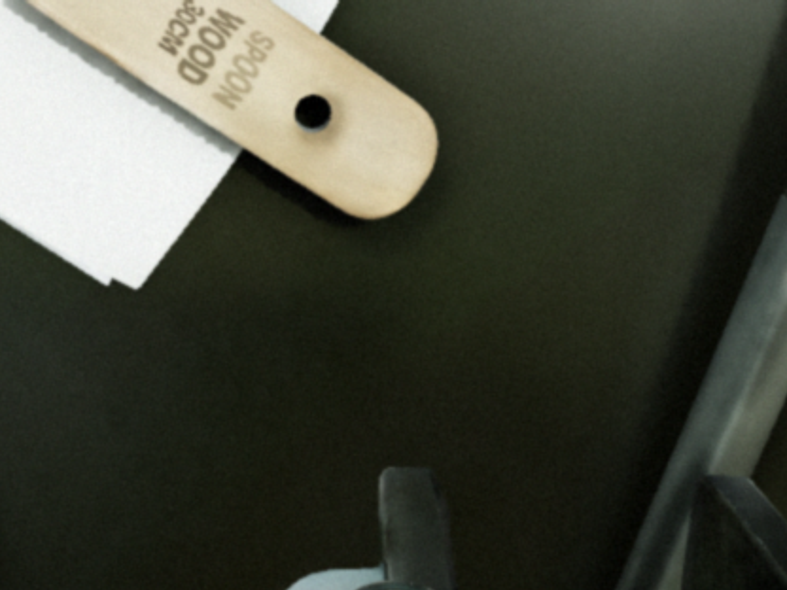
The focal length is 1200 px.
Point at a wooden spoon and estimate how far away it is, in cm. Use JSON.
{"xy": [220, 82], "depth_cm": 19.3}
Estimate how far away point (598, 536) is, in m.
0.225
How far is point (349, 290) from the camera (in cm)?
21.3
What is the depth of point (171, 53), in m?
0.192
